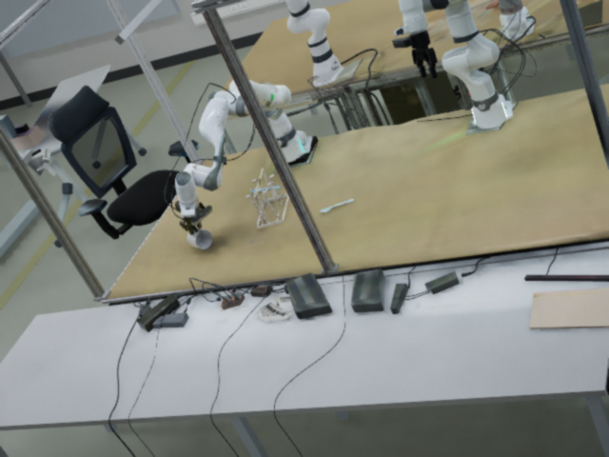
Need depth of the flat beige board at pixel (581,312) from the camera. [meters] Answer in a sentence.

The distance from the camera to the flat beige board at pixel (581,312) comes out to 3.36 meters.

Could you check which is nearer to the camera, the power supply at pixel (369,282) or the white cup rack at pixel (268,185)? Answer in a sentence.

Weighing the power supply at pixel (369,282) against the white cup rack at pixel (268,185) for camera distance, the nearer is the power supply.

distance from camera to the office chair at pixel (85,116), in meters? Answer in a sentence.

The camera depth at the office chair at pixel (85,116) is 6.11 meters.

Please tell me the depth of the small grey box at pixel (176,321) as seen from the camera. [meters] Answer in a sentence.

From the lens, the small grey box at pixel (176,321) is about 4.28 meters away.

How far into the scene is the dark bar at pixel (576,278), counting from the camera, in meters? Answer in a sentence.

Looking through the camera, the dark bar at pixel (576,278) is about 3.51 meters away.

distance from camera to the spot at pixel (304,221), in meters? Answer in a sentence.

The spot at pixel (304,221) lies at roughly 4.02 meters from the camera.

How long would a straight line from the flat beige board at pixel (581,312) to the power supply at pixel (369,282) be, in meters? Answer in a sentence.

The straight-line distance between the flat beige board at pixel (581,312) and the power supply at pixel (369,282) is 0.88 meters.

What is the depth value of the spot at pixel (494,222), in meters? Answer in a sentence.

The estimated depth of the spot at pixel (494,222) from the camera is 3.97 meters.

